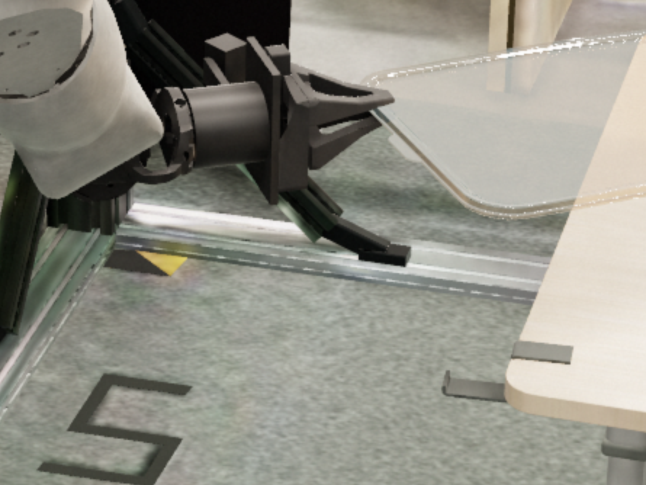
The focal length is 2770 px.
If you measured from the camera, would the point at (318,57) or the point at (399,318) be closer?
the point at (399,318)
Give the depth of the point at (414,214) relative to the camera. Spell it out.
three hundred thirty centimetres
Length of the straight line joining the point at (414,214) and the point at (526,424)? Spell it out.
forty-seven centimetres
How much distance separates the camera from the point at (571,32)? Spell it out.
three hundred seventy-six centimetres
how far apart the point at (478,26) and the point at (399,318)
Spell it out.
eighty centimetres
